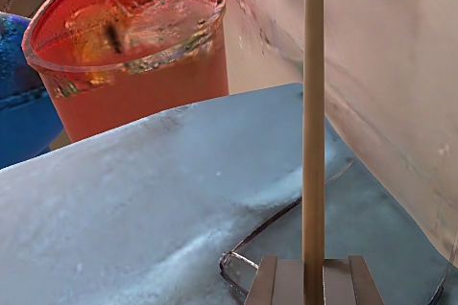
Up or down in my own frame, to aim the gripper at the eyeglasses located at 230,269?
down
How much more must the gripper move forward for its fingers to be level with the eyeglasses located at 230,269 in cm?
~27.6cm
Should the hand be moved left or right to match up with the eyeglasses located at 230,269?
left
